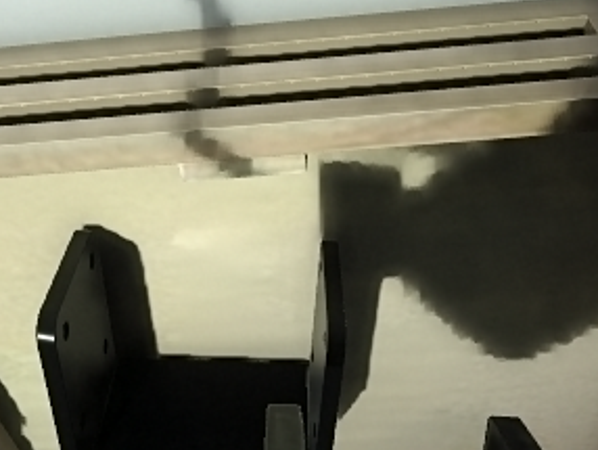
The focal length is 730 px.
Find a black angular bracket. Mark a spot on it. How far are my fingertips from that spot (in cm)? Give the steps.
Where the fingertips would meet: at (389, 441), depth ≈ 17.1 cm
Black angular bracket: at (118, 442), depth ≈ 26.2 cm
Ahead = object depth − fingertip depth = 26.2 − 17.1 = 9.1 cm
Right of the fingertips ≈ -8.6 cm
Down from the fingertips ≈ 1.5 cm
Distance = √(ahead² + right² + down²) = √(9.1² + (-8.6)² + 1.5²) = 12.6 cm
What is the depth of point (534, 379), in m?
0.313
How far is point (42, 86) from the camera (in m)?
0.188
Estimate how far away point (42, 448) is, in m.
0.351
